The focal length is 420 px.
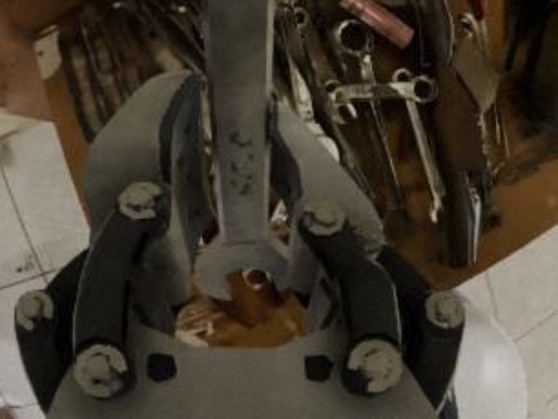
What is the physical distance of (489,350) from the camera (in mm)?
507

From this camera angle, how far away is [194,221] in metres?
0.126

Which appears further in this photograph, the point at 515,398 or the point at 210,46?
the point at 515,398

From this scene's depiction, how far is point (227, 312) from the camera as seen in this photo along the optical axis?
1.164ft

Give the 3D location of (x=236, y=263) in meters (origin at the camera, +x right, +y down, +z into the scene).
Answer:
(-0.018, 0.024, 0.184)

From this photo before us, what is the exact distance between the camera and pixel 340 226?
0.280ft

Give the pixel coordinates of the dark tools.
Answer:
(73,44)

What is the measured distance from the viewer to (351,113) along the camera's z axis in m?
0.331

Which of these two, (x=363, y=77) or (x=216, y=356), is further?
(x=363, y=77)

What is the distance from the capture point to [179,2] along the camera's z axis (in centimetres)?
30.3

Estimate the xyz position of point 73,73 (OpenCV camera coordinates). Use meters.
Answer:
(-0.164, -0.103, 0.296)

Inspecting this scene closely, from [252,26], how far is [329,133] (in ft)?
0.723

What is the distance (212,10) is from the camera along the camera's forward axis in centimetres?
9.1

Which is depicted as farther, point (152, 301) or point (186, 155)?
point (186, 155)

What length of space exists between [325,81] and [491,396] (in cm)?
48.3

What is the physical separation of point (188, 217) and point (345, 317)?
0.213ft

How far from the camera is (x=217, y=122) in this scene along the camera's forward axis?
0.120 metres

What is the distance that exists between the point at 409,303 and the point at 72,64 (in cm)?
31.1
